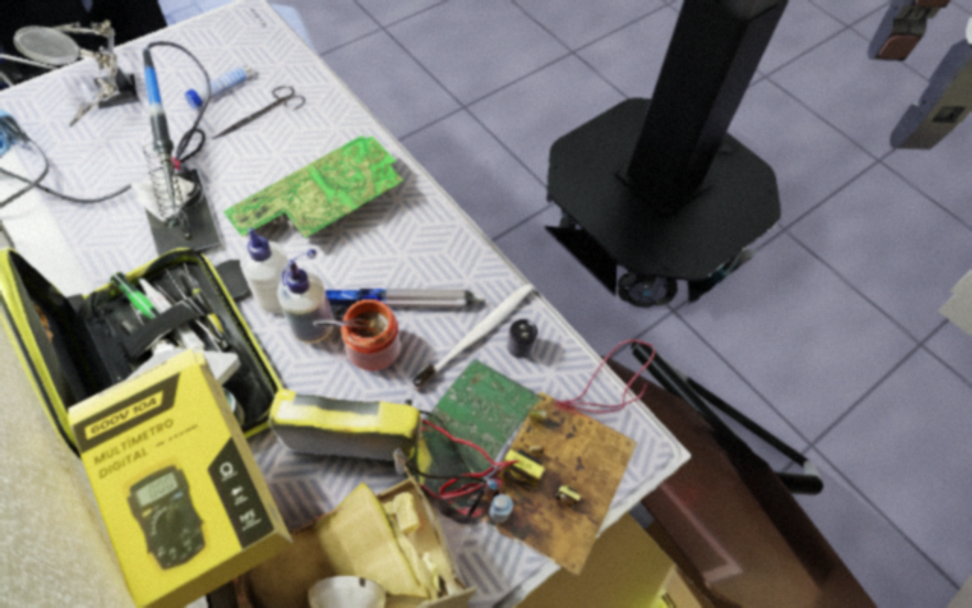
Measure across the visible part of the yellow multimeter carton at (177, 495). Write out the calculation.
Real size ≈ 19.2 cm
Opposite edges: (125, 380), (219, 586)
Size in the image = √((219 - 125)² + (586 - 380)²) = 226 px
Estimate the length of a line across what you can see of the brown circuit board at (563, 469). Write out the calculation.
Real size ≈ 16.1 cm
Opposite edges: (524, 545), (590, 417)
Size in the image = √((590 - 524)² + (545 - 417)²) = 144 px
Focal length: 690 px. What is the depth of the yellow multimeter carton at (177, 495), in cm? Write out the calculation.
Depth = focal length × real size / size in the image = 690 × 19.2 / 226 = 58.6 cm
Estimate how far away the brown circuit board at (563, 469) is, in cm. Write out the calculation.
Depth = focal length × real size / size in the image = 690 × 16.1 / 144 = 77.1 cm
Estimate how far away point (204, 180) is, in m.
0.949
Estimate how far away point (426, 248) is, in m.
0.909
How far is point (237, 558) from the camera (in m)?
0.538
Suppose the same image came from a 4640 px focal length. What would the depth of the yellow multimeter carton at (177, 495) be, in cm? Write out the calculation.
Depth = focal length × real size / size in the image = 4640 × 19.2 / 226 = 394.2 cm
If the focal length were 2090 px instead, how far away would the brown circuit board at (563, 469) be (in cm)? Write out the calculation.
Depth = focal length × real size / size in the image = 2090 × 16.1 / 144 = 233.7 cm
